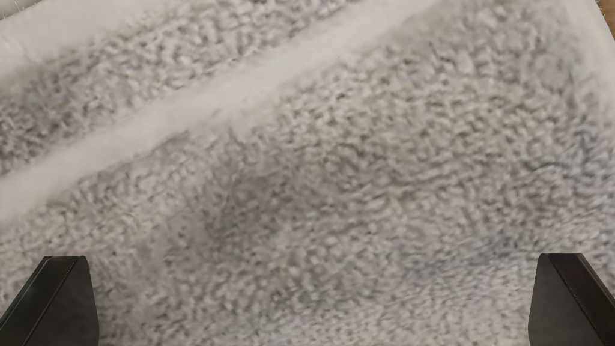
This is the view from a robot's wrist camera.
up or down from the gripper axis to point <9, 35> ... up
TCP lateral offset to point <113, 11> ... 3.9 cm left
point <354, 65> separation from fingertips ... 4.1 cm
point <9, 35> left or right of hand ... left
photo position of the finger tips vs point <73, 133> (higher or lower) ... lower
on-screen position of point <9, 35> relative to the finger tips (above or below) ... above
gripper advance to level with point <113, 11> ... 0.9 cm
